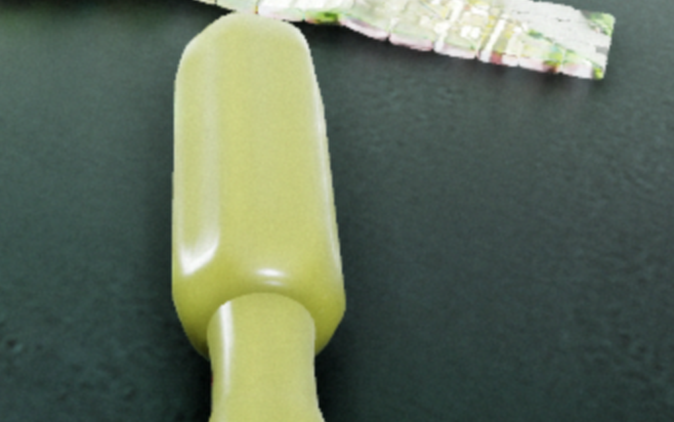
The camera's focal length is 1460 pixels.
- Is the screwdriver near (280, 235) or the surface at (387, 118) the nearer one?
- the screwdriver near (280, 235)
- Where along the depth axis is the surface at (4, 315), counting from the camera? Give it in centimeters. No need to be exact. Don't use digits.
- twenty centimetres
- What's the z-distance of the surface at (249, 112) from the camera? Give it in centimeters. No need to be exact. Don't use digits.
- twenty centimetres
